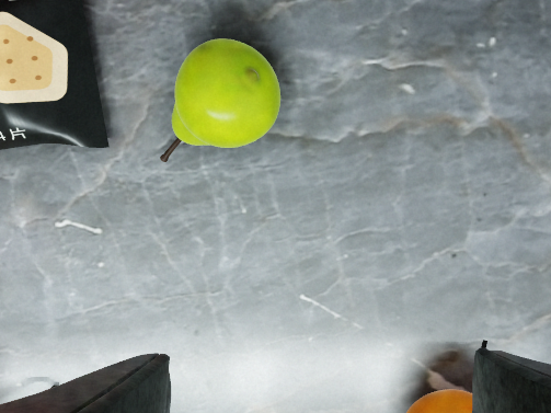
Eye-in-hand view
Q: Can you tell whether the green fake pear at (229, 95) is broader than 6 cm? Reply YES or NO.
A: NO.
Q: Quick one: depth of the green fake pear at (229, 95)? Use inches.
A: 6.4 in.
